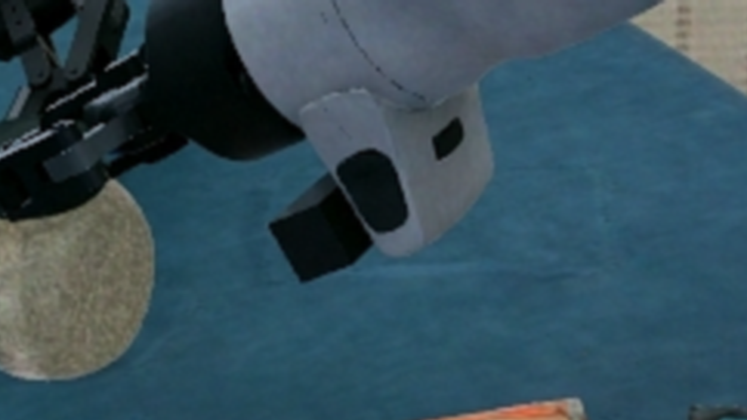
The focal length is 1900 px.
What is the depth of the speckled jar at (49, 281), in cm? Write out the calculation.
True span: about 7.1 cm
Opposite edges: (40, 219), (65, 379)
Span in the image = sqrt((65 - 40)^2 + (379 - 219)^2) = 162 px
Distance = focal length * true span / span in the image = 1900 * 7.1 / 162 = 83.3 cm
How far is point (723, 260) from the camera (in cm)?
101.0
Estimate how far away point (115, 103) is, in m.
0.690
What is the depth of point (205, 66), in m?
0.666
